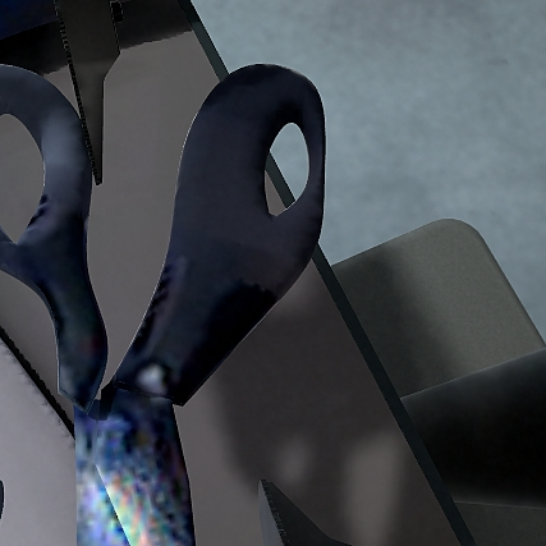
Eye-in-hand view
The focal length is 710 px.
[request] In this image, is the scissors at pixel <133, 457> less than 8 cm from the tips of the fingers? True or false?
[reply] True.
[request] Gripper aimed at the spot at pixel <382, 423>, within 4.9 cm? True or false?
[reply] False.
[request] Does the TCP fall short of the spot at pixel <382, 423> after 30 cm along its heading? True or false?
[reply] False.
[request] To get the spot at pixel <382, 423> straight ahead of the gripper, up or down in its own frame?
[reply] Down.
